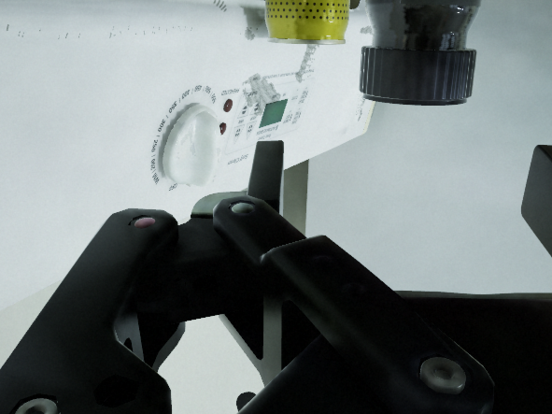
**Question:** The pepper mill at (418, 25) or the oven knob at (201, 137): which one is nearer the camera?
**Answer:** The pepper mill, I think.

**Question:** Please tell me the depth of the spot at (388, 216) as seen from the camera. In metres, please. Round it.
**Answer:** Its depth is about 0.87m.

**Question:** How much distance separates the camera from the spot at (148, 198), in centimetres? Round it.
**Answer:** About 38cm.

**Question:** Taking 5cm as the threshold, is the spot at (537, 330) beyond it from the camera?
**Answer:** yes

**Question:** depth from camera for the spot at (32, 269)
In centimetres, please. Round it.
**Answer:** Roughly 30cm from the viewpoint.

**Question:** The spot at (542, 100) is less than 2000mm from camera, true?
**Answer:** yes

